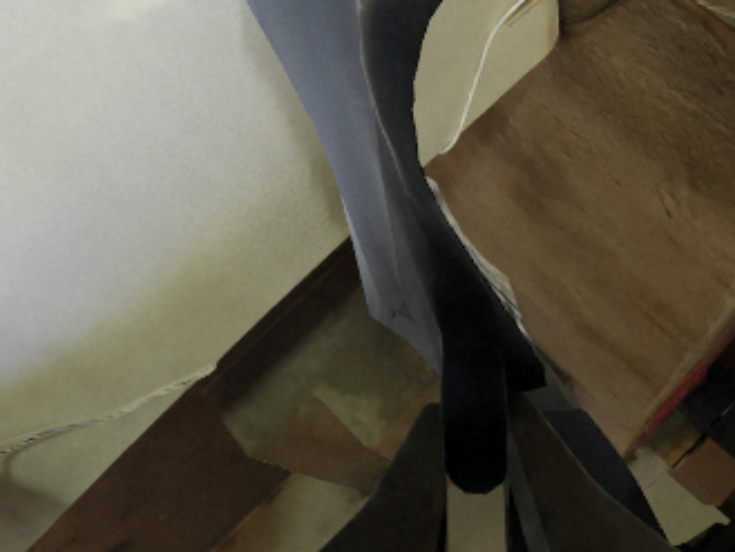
camera depth of pixel (470, 336) (inches) ... 4
pixel (407, 155) distance to camera (inches) ... 3
true distance pixel (597, 539) to pixel (394, 36) (inches) ... 2
